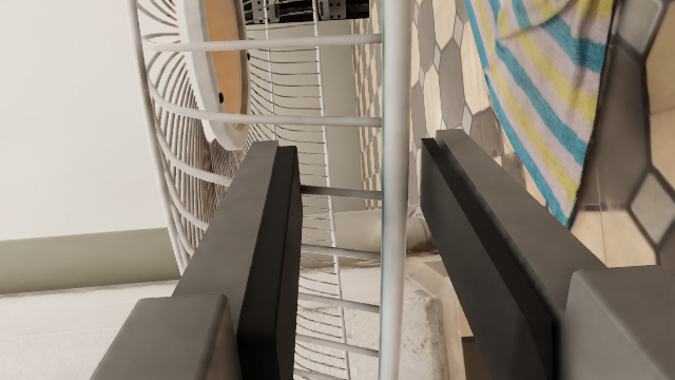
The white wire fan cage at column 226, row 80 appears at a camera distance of 11 inches.
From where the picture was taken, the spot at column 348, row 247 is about 37 inches away.
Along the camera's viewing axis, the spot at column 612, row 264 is 18 inches out.
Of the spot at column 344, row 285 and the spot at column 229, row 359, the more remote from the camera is the spot at column 344, row 285.
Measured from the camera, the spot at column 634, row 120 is 16 inches away.
